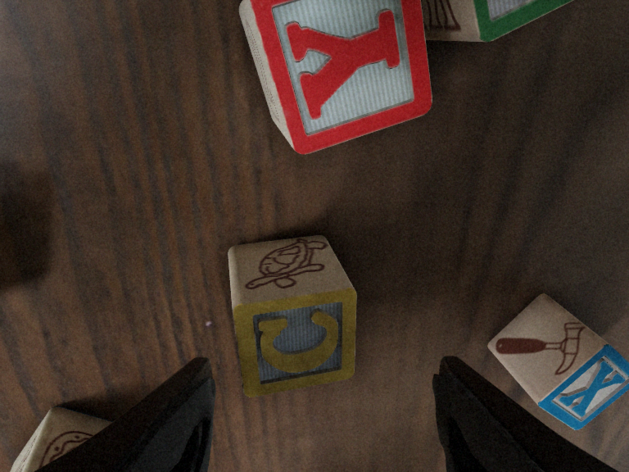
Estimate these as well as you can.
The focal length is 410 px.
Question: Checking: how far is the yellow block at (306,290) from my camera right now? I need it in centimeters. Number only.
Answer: 9.7

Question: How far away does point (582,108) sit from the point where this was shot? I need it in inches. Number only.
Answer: 5.0

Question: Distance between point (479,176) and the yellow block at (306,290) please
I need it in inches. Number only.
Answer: 2.7

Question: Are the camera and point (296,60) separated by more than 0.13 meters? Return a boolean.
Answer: False

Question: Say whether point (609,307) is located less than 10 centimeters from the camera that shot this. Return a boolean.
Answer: False

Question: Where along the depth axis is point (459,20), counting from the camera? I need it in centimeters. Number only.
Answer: 8.2

